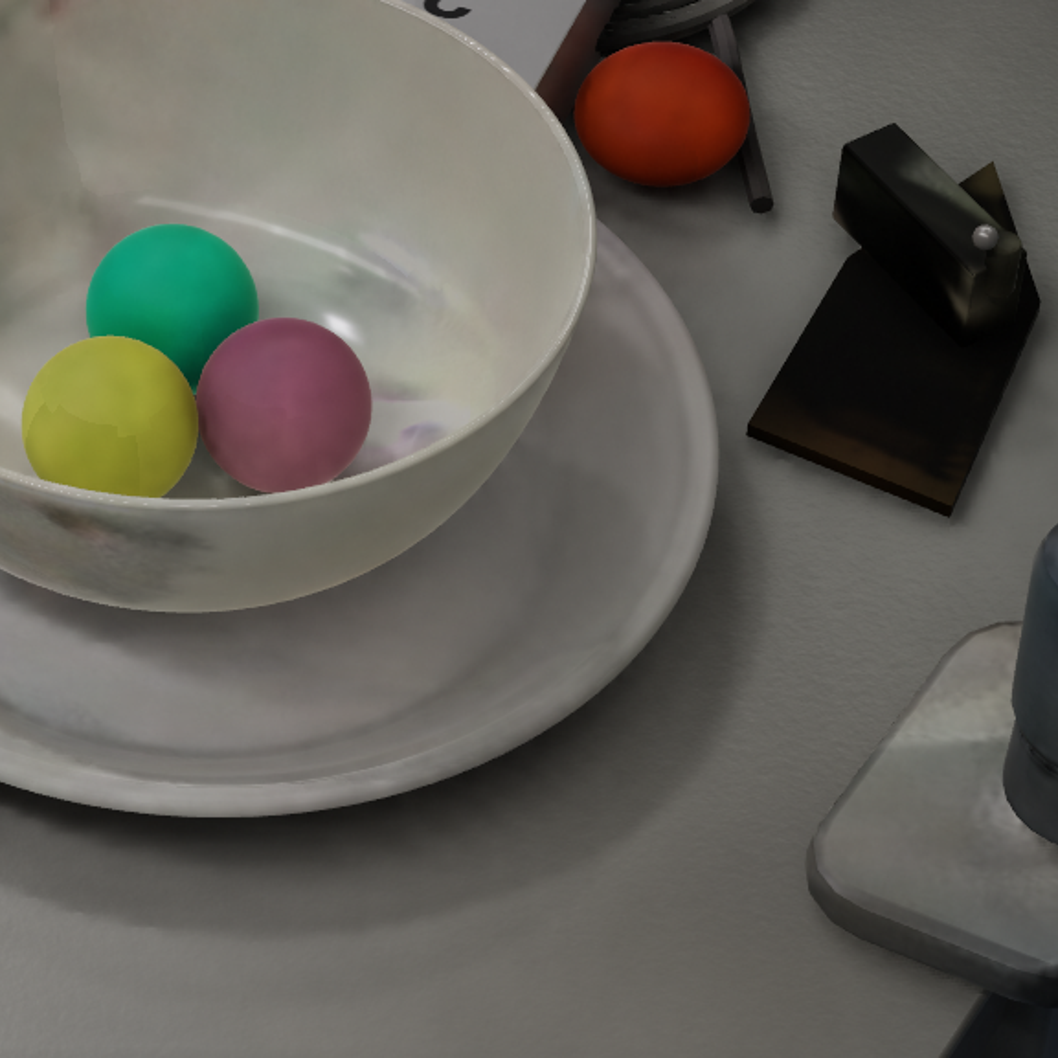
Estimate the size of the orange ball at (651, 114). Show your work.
True size ~ 4.2 cm
Endpoints: (574, 114), (749, 114)
Size in the image = 749 - 574 = 175 px
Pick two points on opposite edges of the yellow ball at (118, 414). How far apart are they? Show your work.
True size ~ 3.9 cm
Endpoints: (23, 401), (198, 426)
Size in the image = sqrt((198 - 23)**2 + (426 - 401)**2) = 177 px
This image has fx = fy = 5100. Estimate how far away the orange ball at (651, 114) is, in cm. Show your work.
Depth = focal length * true size / size in the image = 5100 * 4.2 / 175 = 122.4 cm
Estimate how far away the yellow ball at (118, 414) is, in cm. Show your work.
Depth = focal length * true size / size in the image = 5100 * 3.9 / 177 = 112.4 cm
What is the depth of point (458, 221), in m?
1.164
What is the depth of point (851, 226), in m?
1.212
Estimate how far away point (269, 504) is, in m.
1.048
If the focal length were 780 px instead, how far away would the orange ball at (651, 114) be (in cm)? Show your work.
Depth = focal length * true size / size in the image = 780 * 4.2 / 175 = 18.7 cm
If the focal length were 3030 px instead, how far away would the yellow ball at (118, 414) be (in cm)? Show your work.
Depth = focal length * true size / size in the image = 3030 * 3.9 / 177 = 66.8 cm
